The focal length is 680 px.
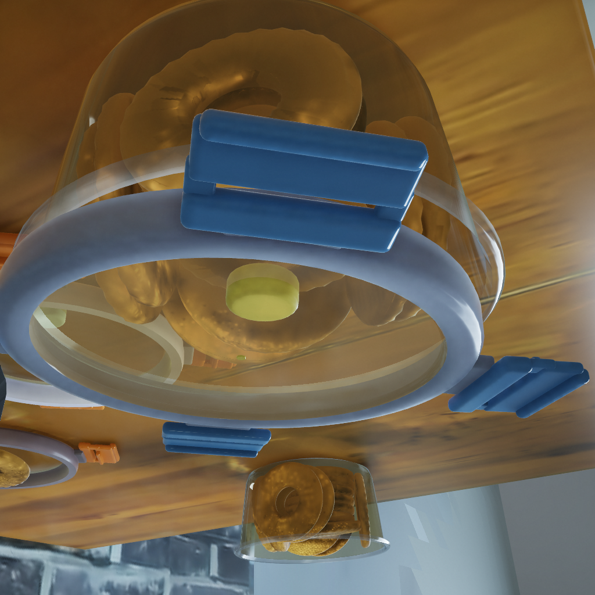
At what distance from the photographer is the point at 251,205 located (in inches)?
4.20

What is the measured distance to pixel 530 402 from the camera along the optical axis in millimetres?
188

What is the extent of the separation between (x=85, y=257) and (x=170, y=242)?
17 mm

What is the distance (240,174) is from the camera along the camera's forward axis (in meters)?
0.101

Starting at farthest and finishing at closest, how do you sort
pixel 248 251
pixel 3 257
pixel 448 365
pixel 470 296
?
pixel 3 257 > pixel 448 365 > pixel 470 296 > pixel 248 251

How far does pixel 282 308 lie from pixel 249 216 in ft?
0.118

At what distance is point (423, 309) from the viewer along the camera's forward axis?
0.464 ft

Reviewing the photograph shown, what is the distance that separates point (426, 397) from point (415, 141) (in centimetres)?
10.5

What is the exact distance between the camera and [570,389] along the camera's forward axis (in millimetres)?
173

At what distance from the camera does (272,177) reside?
0.335 ft

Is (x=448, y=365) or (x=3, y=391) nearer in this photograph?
(x=3, y=391)

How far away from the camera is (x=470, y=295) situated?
143 millimetres

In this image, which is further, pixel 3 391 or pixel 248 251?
pixel 248 251

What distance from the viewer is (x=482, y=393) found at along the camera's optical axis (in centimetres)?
17.9

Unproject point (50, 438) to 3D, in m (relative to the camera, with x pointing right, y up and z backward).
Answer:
(-0.159, -0.090, -0.434)

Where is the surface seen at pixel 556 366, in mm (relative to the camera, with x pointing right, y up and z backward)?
(64, -17, -166)
